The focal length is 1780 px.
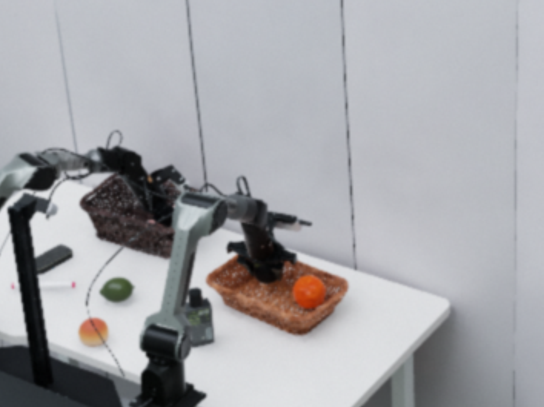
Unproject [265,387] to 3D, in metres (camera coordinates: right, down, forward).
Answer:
(-0.015, 0.396, 3.838)

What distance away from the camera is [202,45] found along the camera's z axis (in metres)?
4.125

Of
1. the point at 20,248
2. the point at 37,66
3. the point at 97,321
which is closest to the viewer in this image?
the point at 20,248

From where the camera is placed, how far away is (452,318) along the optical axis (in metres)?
4.115

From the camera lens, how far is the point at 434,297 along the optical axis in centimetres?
409.4

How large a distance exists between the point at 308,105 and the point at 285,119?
0.272 ft

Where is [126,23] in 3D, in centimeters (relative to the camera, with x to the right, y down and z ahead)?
(-34.5, -42.8, 423.3)

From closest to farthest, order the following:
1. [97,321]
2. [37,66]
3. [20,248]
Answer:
[20,248], [97,321], [37,66]

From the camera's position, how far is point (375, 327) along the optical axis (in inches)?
157.63

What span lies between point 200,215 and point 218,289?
427 mm

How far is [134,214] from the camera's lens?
447.0 cm

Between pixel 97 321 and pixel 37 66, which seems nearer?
pixel 97 321

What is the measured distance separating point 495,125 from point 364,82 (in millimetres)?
329

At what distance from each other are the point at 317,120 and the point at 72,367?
2.577ft

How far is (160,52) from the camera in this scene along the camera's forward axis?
4.215 meters

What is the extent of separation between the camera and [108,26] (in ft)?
14.025

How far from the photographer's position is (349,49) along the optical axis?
3.908 metres

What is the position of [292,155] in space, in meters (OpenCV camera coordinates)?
(0.048, -0.111, 4.157)

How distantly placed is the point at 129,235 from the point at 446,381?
83.1cm

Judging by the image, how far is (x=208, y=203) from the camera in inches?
144.60

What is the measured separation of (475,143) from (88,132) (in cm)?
113.3
